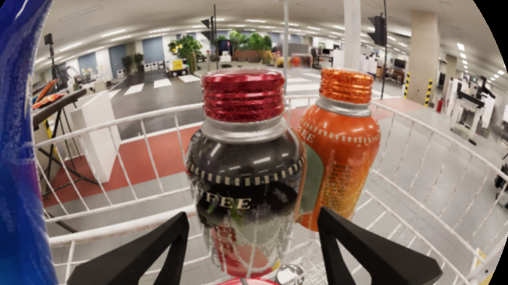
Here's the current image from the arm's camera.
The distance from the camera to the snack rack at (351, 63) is 0.18 metres.
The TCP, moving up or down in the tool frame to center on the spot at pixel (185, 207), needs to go 0.04 metres down.
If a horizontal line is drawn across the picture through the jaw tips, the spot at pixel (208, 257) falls below it.
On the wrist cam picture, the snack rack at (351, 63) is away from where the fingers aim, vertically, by 0.10 metres up.
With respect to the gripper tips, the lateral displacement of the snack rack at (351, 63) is 0.11 metres right.
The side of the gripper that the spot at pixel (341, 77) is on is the right.
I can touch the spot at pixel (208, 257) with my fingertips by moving 0.03 metres left, 0.05 metres down and 0.01 metres forward.
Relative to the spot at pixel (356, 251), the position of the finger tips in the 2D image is higher.
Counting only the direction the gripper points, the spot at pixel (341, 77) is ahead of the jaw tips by 0.03 metres.
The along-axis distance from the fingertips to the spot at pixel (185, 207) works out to 0.06 metres.
